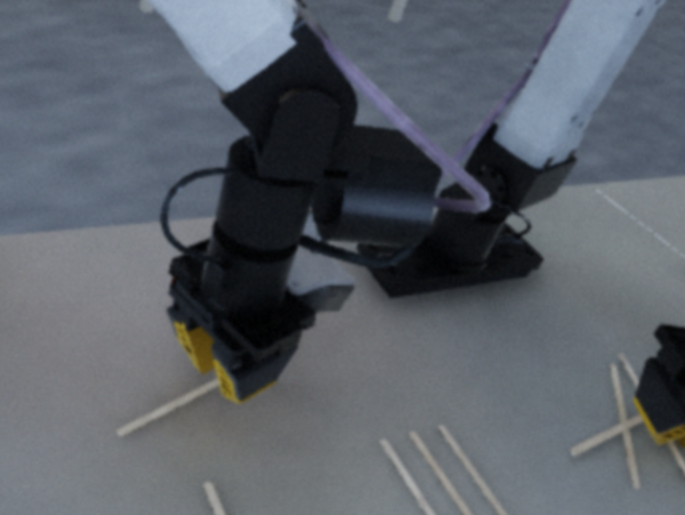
Query: Please compute the straight-line distance between point [520, 298] and point [78, 260]. In mm, please.
Result: 443
Query: What depth does the camera see point [566, 108] at? In mm, please.
Result: 624
Query: From the camera, how far is point [528, 470]? In mm, please.
Result: 608
Query: I wonder if point [520, 298] is further away from the camera than point [548, 514].
Result: yes
Query: Who's closer to the camera, point [206, 340] or point [78, 260]?
Result: point [206, 340]
Query: Depth of point [10, 238] from the viewer? In mm, please.
Result: 615
